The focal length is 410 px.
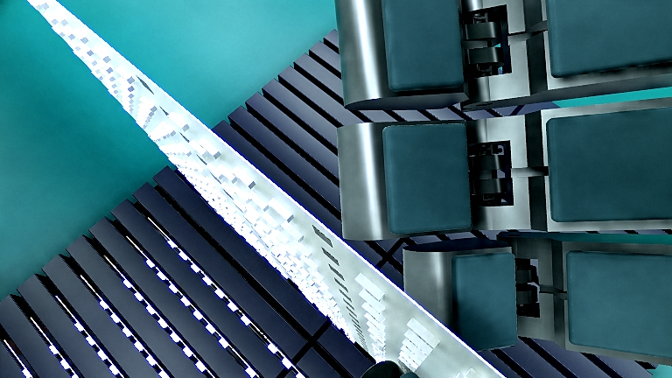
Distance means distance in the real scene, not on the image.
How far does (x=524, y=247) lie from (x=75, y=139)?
0.293 metres

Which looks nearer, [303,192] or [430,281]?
[430,281]

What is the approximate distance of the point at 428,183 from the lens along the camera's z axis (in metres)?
0.085

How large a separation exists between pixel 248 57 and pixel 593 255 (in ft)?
0.913

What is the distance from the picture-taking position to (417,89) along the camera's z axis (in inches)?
3.30

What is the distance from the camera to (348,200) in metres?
0.088

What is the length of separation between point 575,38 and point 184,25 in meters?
0.314

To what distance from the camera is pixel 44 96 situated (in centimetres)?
30.0

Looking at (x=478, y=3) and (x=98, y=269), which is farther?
(x=98, y=269)

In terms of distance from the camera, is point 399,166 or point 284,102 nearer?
point 399,166

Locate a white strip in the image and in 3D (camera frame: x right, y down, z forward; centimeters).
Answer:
(206,278), at (-7.3, 5.1, 23.3)

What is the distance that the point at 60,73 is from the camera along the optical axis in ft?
1.013

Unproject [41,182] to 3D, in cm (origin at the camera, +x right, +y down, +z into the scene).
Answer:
(-19.3, -0.4, 27.2)

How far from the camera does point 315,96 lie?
28.4 centimetres

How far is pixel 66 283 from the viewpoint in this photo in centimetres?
23.2

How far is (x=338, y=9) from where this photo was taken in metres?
0.088

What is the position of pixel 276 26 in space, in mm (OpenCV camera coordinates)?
(-47, -128, 328)

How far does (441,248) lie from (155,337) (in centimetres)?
18.2
